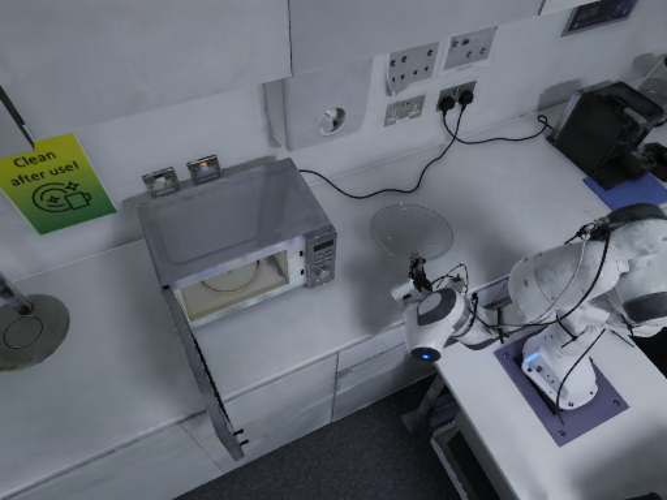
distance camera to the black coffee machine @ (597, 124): 1.52 metres.
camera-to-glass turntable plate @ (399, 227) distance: 1.39 metres.
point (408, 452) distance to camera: 1.92 metres.
